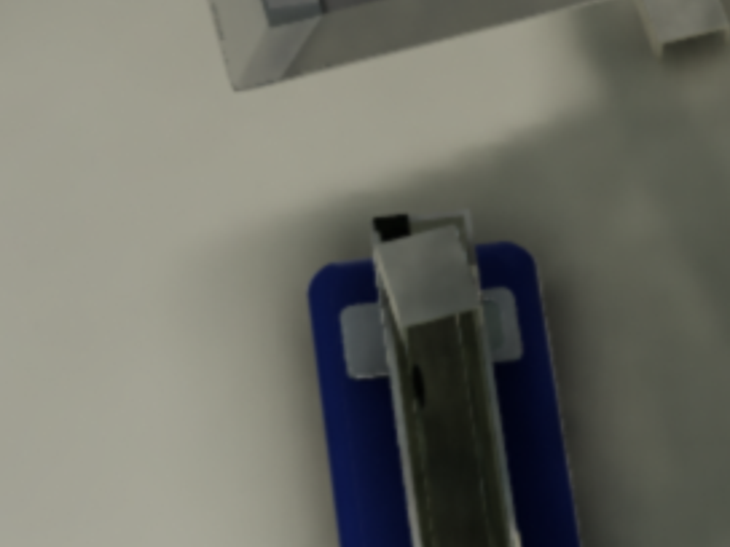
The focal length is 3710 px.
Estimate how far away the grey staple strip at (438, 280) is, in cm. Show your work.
Actual size ≈ 1.3 cm
Opposite edges: (389, 296), (472, 270)
Apparent size = sqrt((472 - 389)^2 + (296 - 270)^2) = 87 px
Depth = focal length * actual size / apparent size = 3710 * 1.3 / 87 = 55.4 cm
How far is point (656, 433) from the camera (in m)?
0.572
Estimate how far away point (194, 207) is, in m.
0.589
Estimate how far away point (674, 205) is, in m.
0.588
